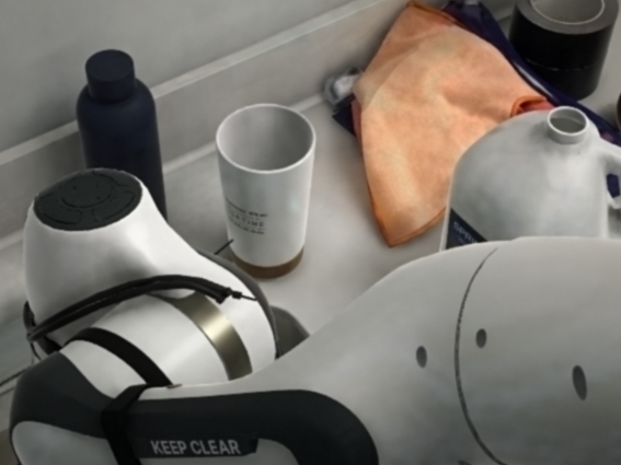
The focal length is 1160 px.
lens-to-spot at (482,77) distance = 47.4 inches.
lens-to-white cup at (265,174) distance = 39.6 inches.
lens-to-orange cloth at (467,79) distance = 47.2 inches.
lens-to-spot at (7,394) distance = 40.8 inches.
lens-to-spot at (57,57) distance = 41.9 inches.
